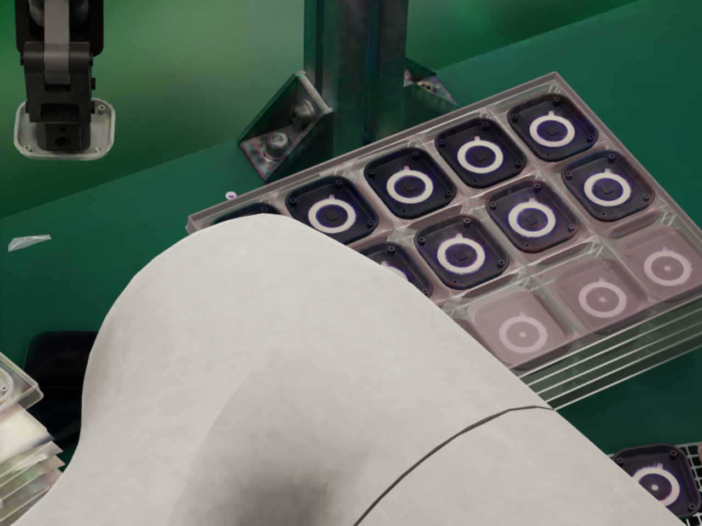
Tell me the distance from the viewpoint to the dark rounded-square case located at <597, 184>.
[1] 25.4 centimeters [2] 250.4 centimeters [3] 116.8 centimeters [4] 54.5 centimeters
[3]
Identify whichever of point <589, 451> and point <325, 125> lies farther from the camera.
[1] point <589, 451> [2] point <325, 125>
[2]
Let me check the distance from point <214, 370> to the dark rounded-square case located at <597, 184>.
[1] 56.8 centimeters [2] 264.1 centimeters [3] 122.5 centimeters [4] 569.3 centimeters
[1]
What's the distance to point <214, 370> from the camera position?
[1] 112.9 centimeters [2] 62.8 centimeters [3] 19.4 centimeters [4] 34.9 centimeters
[2]
